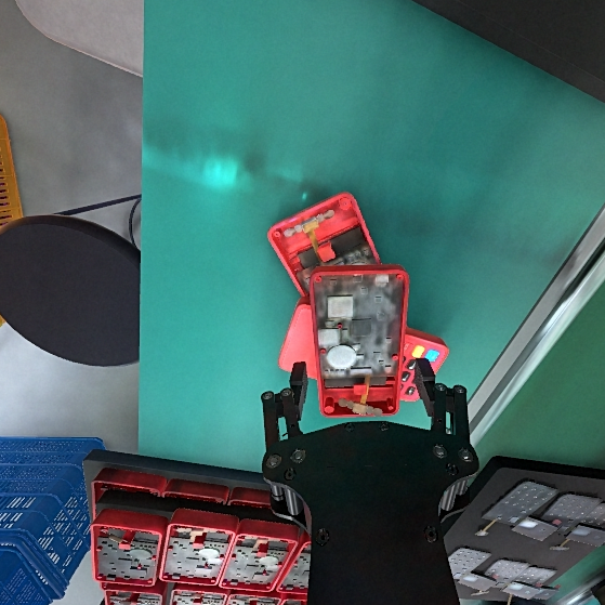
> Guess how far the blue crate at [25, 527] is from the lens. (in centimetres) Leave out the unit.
121.3
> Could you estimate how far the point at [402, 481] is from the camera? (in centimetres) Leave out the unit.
10.4
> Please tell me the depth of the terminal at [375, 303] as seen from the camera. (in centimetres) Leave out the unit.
17.6
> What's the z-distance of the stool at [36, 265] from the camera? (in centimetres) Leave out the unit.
58.5
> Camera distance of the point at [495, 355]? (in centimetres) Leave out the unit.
22.7
